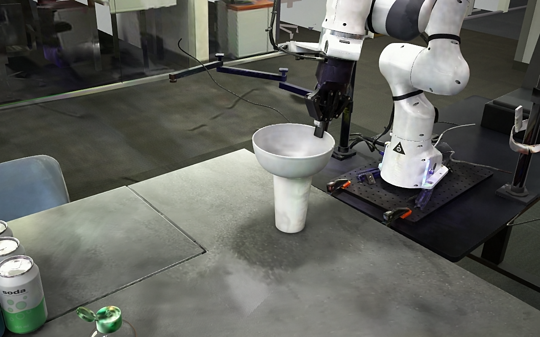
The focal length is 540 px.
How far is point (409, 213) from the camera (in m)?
1.474
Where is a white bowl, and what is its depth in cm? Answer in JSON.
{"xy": [280, 141], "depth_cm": 119.6}
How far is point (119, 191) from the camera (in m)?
1.335
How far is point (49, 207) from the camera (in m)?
1.663
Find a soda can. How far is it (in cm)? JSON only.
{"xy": [16, 282], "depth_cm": 84.8}
